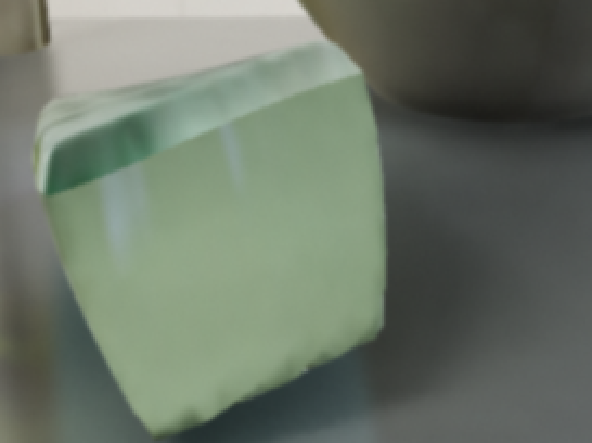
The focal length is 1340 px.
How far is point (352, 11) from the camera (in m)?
0.341
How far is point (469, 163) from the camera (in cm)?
32.8
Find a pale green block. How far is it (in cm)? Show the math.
Position in the image: (213, 287)
Edges: (67, 277), (383, 208)
Size in pixels = sqrt((383 - 67)**2 + (277 - 208)**2) = 323 px
Real size ~ 5.4 cm
Distance from the camera = focal length * real size / size in pixels = 1340 * 5.4 / 323 = 22.4 cm
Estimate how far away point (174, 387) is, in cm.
20.8
